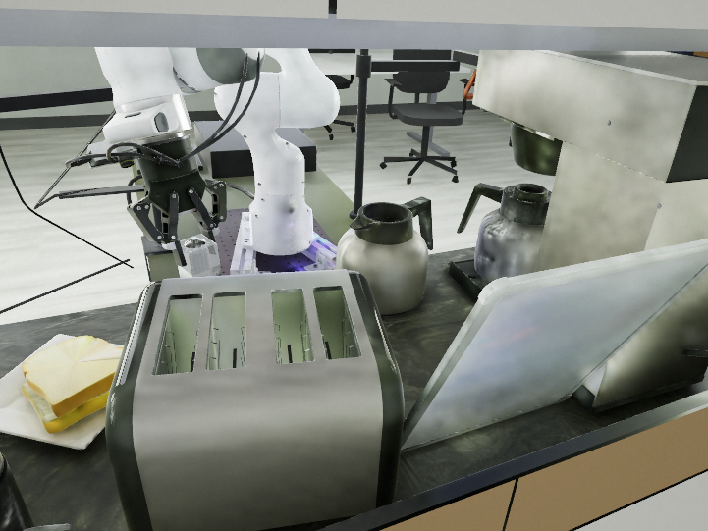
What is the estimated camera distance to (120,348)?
0.788 m

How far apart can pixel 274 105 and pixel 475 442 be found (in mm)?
755

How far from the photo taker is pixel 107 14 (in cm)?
46.3

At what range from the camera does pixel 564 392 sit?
0.720 m

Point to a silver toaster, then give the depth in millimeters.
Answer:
[270,366], 523 millimeters

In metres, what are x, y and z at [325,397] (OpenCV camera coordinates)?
(-0.026, 0.124, 0.507)

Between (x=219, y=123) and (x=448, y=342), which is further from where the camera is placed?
(x=219, y=123)

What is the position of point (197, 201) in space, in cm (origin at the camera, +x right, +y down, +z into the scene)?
(-22.2, -9.1, 78.2)

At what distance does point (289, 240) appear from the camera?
123.5 cm

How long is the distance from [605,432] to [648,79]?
0.388 metres

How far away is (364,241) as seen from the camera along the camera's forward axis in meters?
0.907

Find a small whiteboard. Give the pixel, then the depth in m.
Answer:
(534,337), 0.502 m

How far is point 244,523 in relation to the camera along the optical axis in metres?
0.552

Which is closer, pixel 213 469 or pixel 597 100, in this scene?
pixel 213 469

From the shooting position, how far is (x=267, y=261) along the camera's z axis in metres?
1.305

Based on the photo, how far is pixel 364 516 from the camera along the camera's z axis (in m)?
0.475

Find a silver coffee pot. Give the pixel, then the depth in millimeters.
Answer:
[387, 235], 891 millimeters

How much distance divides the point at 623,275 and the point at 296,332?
39.0cm

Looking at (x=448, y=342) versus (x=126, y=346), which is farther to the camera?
(x=448, y=342)

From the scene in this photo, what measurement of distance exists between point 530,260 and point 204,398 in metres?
0.671
